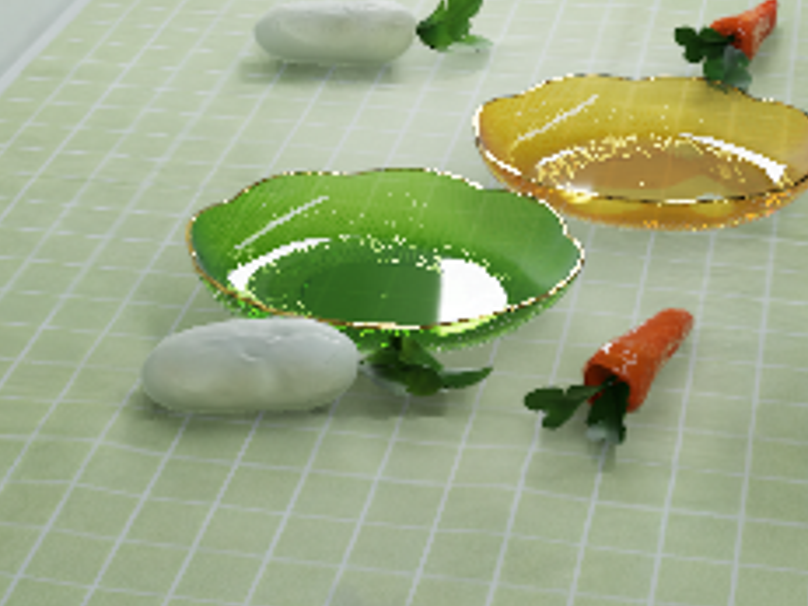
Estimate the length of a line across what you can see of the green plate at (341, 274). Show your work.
Real span: about 24.3 cm
Edge pixels: (196, 269), (584, 254)
Apparent span = sqrt((584 - 196)^2 + (269 - 254)^2) = 388 px
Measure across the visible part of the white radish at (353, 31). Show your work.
Real span: about 16.5 cm
Edge pixels: (259, 42), (468, 18)
Apparent span = sqrt((468 - 259)^2 + (42 - 18)^2) = 210 px
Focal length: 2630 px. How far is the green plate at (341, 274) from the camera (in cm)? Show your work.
Distance from the camera = focal length * real span / apparent span = 2630 * 24.3 / 388 = 164.7 cm
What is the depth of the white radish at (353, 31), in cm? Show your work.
Distance from the camera = focal length * real span / apparent span = 2630 * 16.5 / 210 = 206.6 cm
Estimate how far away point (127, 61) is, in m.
2.077
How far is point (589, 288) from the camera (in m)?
1.668
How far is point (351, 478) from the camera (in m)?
1.428
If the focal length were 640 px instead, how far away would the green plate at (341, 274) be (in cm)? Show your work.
Distance from the camera = focal length * real span / apparent span = 640 * 24.3 / 388 = 40.1 cm
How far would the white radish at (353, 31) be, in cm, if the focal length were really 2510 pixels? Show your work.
Distance from the camera = focal length * real span / apparent span = 2510 * 16.5 / 210 = 197.2 cm
